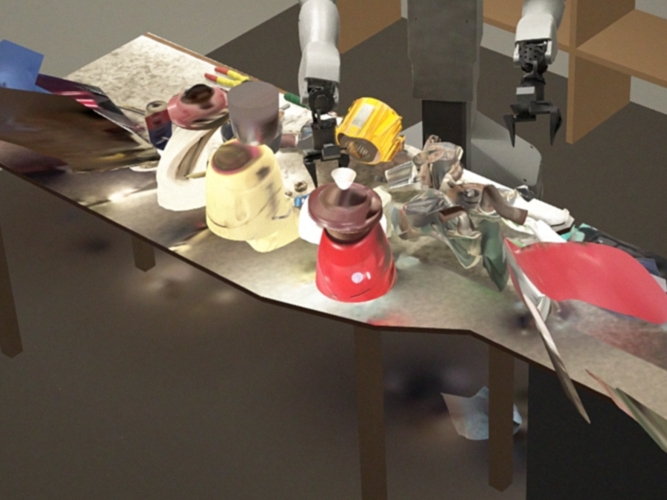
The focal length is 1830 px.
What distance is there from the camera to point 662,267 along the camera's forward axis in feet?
14.27

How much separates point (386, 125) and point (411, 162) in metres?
0.14

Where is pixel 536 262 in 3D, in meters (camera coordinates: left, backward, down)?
(-0.443, -4.005, 0.027)

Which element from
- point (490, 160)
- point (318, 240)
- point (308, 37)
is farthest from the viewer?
point (490, 160)

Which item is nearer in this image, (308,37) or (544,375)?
(544,375)

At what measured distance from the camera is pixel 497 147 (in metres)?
5.34

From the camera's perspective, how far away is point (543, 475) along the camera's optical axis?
14.238 ft

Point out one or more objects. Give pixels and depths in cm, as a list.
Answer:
- maroon round disc (345,200): 401.9 cm
- yellow motor casing (376,135): 460.7 cm
- dark grey container (255,127): 422.4 cm

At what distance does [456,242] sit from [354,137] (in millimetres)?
532

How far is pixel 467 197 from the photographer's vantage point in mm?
4537

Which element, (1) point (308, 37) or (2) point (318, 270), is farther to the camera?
(1) point (308, 37)

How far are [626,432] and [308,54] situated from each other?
50.03 inches

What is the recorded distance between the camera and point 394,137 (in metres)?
4.68

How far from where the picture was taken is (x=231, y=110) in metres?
4.23

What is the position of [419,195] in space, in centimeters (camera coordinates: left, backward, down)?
(-20.7, -440.5, -13.1)

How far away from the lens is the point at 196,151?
14.453 ft

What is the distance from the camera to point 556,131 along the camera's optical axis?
440.3cm

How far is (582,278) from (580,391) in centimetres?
27.8
